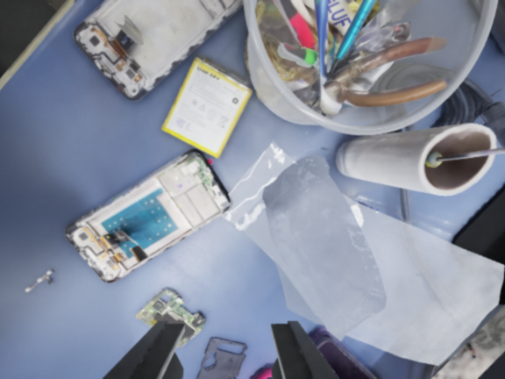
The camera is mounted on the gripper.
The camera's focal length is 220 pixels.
Aiming the tool tip at the spot at <155, 4> without moving forward requires 2.7 inches to the left and 9.3 inches up.
To center the yellow edged phone battery on the tool axis, the gripper moves 0.7 inches to the left and 6.5 inches up.
Depth-wise, along the approach, the translucent grey bag at <316, 221> lies in front of the fingers by 4.4 inches.
With the gripper as reference, the green circuit board at <164, 314> sits to the left.
